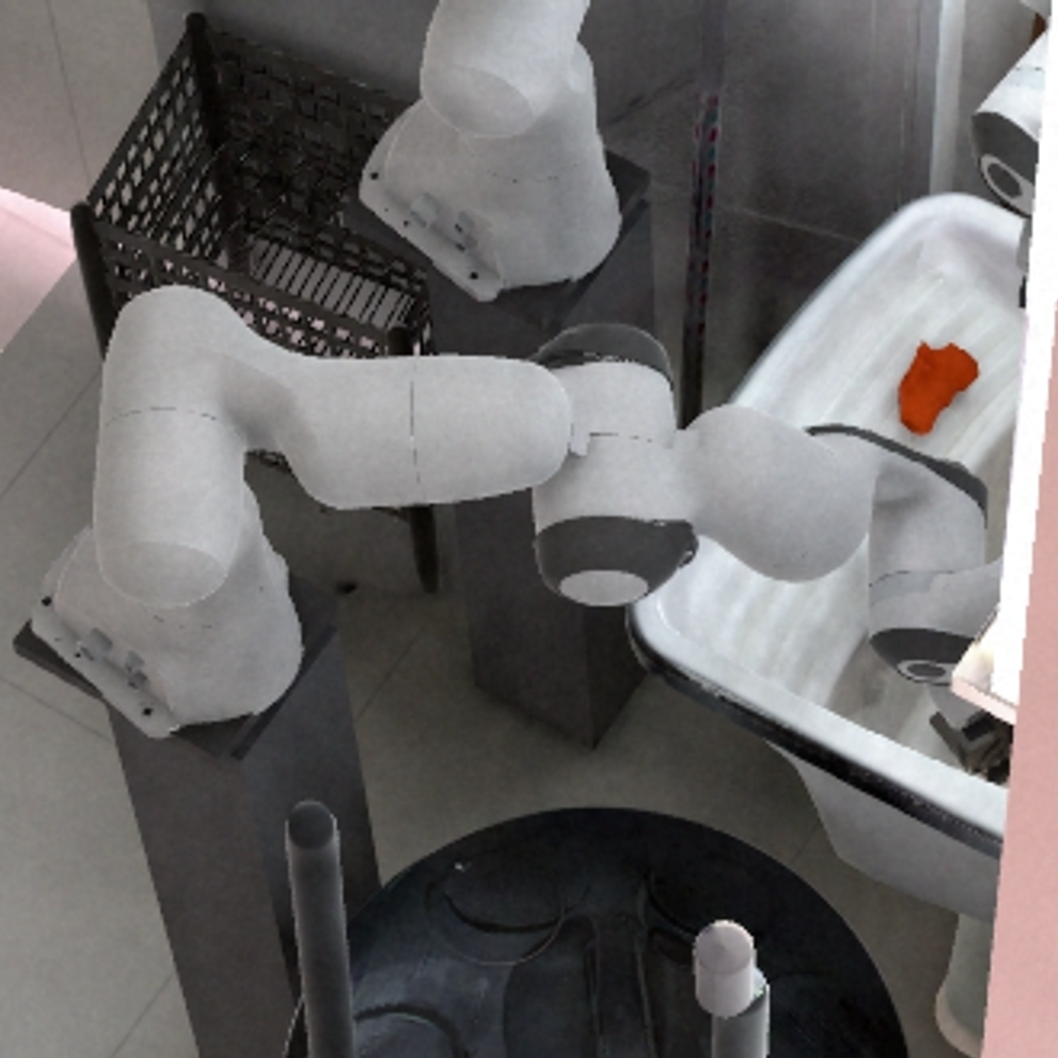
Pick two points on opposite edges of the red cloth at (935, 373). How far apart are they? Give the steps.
Real span ≈ 7.4 cm
Opposite edges: (901, 413), (958, 348)
Span in the image = √((958 − 901)² + (413 − 348)²) = 86 px
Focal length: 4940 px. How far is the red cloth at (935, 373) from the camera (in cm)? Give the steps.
Distance = focal length × real span / span in the image = 4940 × 7.4 / 86 = 425.1 cm
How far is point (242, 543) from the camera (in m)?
3.740
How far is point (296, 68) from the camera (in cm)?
470.1
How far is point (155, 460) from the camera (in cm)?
364.0
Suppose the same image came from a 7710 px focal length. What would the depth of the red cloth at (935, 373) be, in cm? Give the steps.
Distance = focal length × real span / span in the image = 7710 × 7.4 / 86 = 663.4 cm
